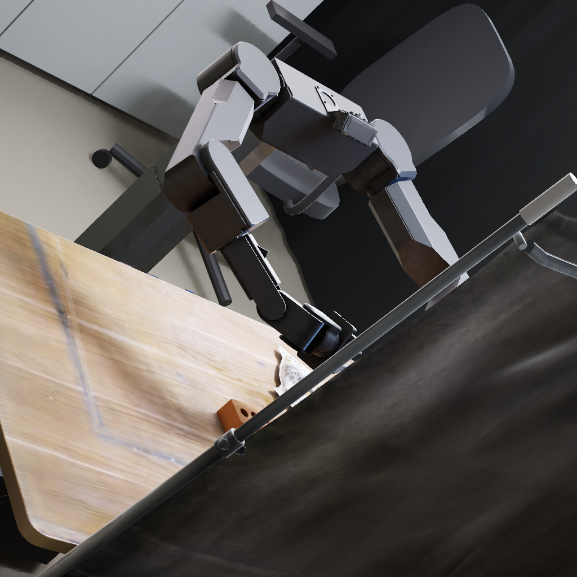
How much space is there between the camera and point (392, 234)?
12.718 ft

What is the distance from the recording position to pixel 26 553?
4.23 m

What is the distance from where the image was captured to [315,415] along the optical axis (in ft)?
8.89

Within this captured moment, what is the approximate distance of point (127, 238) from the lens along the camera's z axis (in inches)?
157.36

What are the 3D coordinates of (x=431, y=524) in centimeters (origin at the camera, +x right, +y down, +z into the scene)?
(22.7, 37.4, 312.3)

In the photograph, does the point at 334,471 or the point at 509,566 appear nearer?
the point at 334,471

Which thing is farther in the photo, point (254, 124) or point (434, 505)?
point (254, 124)

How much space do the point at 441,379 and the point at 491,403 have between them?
0.14m

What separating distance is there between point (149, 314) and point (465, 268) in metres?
1.09

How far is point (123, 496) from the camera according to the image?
3.06 metres

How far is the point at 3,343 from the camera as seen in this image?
10.166ft

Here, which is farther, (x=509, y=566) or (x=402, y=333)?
(x=509, y=566)

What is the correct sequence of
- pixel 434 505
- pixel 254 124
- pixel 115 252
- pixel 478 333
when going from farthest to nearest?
pixel 115 252 > pixel 254 124 > pixel 434 505 > pixel 478 333

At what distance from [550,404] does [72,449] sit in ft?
2.42

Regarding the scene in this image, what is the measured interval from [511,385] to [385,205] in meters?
1.05

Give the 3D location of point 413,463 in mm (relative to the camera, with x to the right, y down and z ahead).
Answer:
(186, 261, 2934)

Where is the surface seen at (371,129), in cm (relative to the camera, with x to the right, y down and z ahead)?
(15.7, -30.1, 371.5)

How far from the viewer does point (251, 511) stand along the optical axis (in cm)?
287.5

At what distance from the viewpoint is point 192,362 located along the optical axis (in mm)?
3518

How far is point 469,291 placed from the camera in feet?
8.61

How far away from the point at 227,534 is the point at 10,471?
33.2 cm

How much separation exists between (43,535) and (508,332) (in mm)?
728

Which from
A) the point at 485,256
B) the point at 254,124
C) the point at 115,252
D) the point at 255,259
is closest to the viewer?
the point at 485,256
